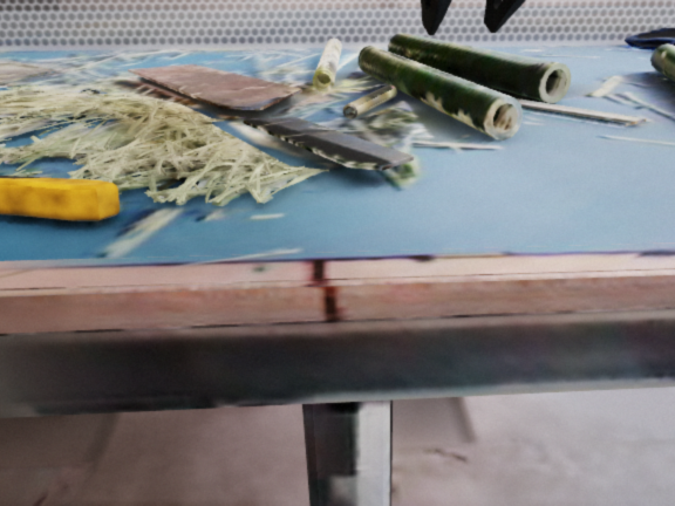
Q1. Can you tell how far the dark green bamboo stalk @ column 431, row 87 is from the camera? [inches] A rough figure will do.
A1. Approx. 16 inches

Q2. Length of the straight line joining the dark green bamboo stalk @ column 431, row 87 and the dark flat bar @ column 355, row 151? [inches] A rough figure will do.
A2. Approx. 6 inches

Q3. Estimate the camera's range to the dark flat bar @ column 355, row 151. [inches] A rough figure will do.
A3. Approx. 12 inches

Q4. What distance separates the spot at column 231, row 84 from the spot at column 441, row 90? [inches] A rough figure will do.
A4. Approx. 7 inches

